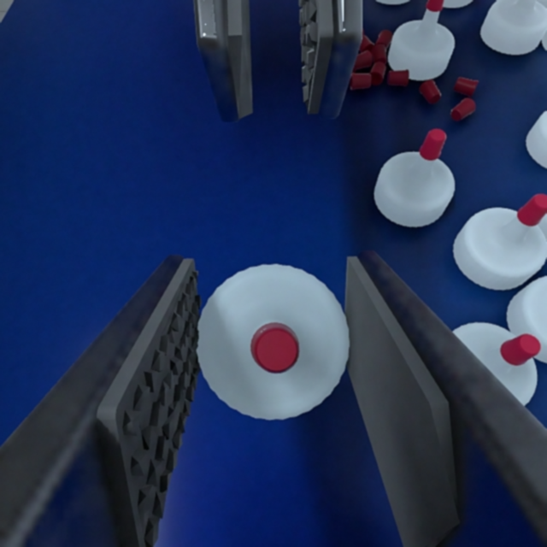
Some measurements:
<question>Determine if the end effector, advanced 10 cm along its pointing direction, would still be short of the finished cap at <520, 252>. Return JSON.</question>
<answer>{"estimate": false}</answer>
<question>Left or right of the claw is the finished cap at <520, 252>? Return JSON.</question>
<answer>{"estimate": "right"}</answer>
